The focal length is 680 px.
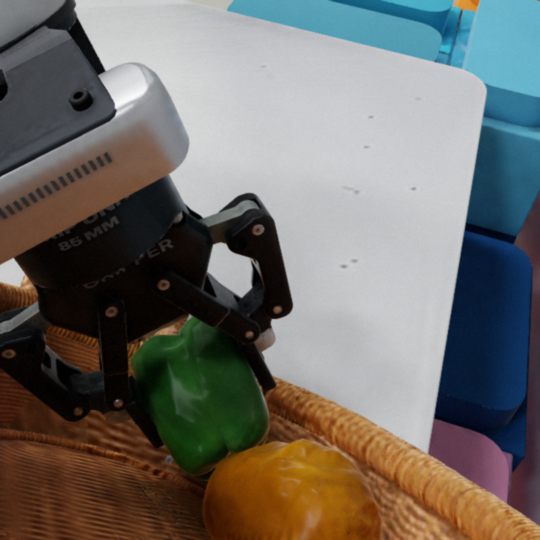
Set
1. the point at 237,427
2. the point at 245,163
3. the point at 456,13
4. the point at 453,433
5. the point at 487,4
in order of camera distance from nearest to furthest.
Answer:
the point at 237,427
the point at 245,163
the point at 453,433
the point at 487,4
the point at 456,13

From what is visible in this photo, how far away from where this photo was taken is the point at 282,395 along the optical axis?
1.326 ft

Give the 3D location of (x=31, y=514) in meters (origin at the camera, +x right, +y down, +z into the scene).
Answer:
(-0.098, 0.101, 0.281)

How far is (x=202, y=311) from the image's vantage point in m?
0.318

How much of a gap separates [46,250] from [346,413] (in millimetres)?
194

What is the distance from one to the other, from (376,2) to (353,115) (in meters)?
0.333

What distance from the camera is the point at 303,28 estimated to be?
0.832 meters

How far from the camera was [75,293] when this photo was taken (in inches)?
11.82

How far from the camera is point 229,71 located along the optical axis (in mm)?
689

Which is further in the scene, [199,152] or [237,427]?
[199,152]

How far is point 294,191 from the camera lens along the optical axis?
22.44 inches

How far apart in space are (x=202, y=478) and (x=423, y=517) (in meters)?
0.118

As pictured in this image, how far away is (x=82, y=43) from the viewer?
0.836ft

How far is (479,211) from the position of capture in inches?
34.86

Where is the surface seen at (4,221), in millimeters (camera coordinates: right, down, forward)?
(-70, -13, 179)

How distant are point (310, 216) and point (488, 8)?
55.3 centimetres

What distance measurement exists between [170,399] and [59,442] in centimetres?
7.8

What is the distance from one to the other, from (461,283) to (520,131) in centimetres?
19.1

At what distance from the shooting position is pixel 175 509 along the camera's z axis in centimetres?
34.3

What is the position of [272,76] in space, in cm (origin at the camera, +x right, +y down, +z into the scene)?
(0.3, -19.6, 69.1)

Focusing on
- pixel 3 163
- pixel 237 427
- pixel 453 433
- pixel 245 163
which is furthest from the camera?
pixel 453 433

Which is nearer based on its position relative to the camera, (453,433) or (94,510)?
(94,510)

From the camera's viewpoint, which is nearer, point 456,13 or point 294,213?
point 294,213
